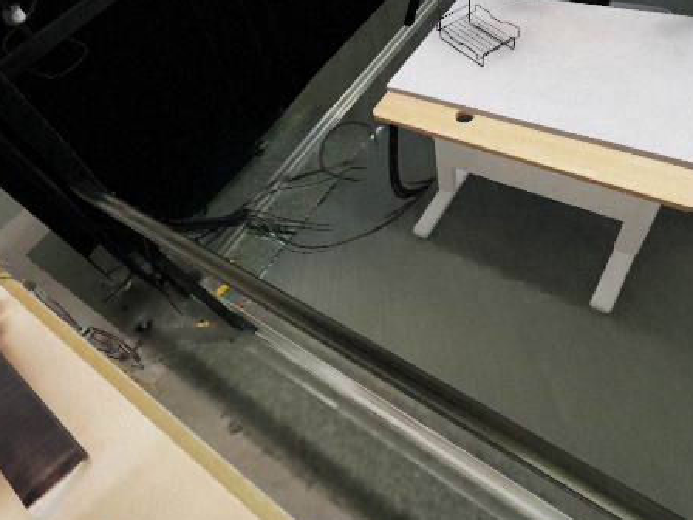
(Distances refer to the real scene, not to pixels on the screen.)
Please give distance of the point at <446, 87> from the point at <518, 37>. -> A straight line from the point at <446, 87> to the point at <518, 37> would be 0.9 feet long.
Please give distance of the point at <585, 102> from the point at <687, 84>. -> A straight line from the point at <585, 102> to the point at <687, 84> would be 0.7 feet long.
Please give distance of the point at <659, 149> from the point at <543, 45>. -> A straight line from the point at <659, 149> to the point at <543, 45> would be 1.5 feet long.
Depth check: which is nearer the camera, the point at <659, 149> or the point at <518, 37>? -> Looking at the point at <659, 149> and the point at <518, 37>, the camera sits closer to the point at <659, 149>.
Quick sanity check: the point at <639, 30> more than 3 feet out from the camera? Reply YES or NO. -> YES
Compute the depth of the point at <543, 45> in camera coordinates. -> The photo places the point at <543, 45> at a depth of 4.4 feet.
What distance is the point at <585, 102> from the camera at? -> Relative to the camera, the point at <585, 102> sits at a depth of 3.9 feet.
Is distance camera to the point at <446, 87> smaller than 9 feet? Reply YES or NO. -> YES
